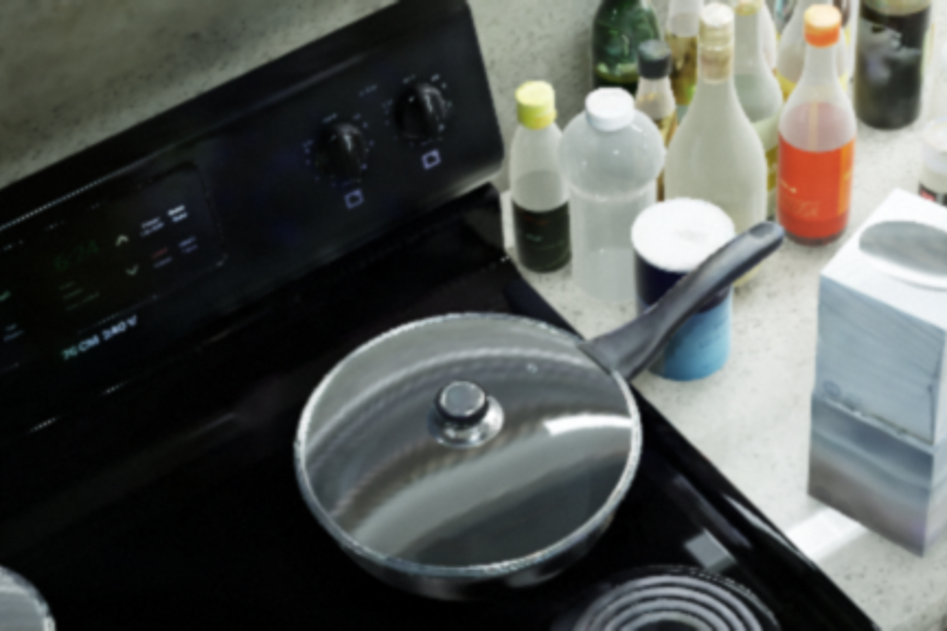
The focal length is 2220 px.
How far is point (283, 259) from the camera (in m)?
1.783
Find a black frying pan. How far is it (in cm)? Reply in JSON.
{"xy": [612, 353], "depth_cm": 177.3}
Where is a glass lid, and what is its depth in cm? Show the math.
Pixel: (411, 437)
Edges: (294, 445), (640, 445)
Apparent size = 640 - 294 = 346 px
Real size ≈ 27.0 cm
Distance = focal length * real size / apparent size = 2220 * 27.0 / 346 = 173.2 cm
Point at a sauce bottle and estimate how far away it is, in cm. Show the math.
Pixel: (818, 161)
Edges: (778, 143), (854, 147)
Apparent size = sqrt((854 - 778)^2 + (147 - 143)^2) = 76 px
Real size ≈ 6.6 cm
Distance = focal length * real size / apparent size = 2220 * 6.6 / 76 = 192.8 cm
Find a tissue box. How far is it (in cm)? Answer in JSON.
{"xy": [899, 489], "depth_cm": 172.8}
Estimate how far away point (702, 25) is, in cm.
181.8
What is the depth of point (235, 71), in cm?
183.1
